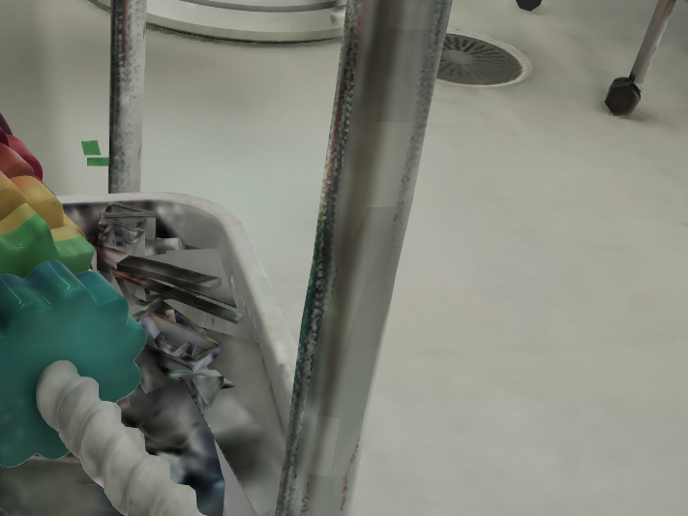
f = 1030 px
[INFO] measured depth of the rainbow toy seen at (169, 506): 16.1 inches
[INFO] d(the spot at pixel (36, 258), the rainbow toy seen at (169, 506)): 6.4 inches
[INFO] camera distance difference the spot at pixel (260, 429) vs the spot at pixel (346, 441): 9.7 inches
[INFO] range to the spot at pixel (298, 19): 67.6 inches
